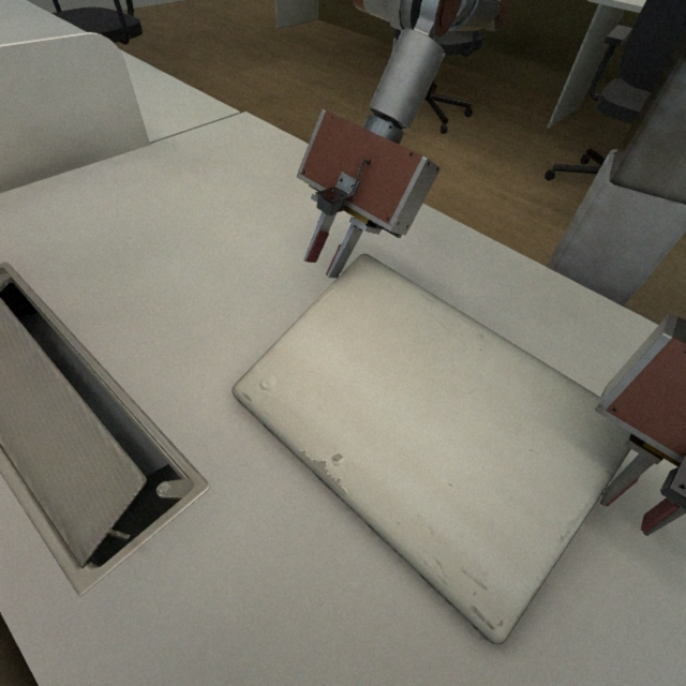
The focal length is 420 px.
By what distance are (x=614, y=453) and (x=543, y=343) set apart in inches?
9.06

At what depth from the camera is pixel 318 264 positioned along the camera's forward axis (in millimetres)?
681

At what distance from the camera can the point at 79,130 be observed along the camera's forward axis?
2.591ft

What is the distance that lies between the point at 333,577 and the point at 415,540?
8.5cm

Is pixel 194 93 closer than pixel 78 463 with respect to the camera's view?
No

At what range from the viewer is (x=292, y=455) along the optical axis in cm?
46.9

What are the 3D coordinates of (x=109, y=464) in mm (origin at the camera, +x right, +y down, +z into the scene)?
(-229, 120, 409)

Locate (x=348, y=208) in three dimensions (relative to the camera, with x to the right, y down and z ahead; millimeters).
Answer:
(7, -159, 489)

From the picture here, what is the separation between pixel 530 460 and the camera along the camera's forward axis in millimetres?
404

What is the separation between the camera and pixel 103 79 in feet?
2.53

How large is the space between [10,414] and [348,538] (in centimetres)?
40.0

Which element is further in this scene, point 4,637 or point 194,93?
point 194,93

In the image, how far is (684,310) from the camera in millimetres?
1770

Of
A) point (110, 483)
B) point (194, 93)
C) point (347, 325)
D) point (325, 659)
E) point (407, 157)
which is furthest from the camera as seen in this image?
point (194, 93)

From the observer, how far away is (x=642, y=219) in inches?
25.58

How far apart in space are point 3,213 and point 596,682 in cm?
102.1

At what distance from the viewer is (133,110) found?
0.84 metres
